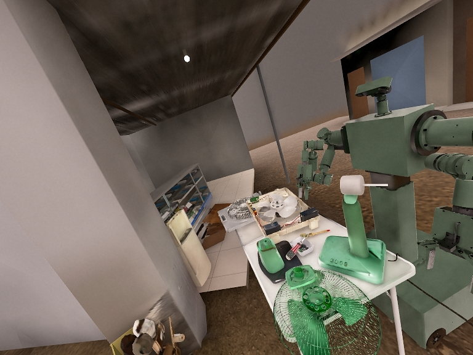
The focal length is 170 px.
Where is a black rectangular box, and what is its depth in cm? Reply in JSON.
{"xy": [308, 213], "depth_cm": 109.6}
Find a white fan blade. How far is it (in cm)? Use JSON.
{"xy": [290, 206], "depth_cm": 119.0}
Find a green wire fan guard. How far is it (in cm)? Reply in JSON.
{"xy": [321, 290], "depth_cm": 66.9}
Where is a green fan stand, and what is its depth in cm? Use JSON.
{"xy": [370, 256], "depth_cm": 76.2}
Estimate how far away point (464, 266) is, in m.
0.958
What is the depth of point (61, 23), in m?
1.033
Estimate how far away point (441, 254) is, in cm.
105.3
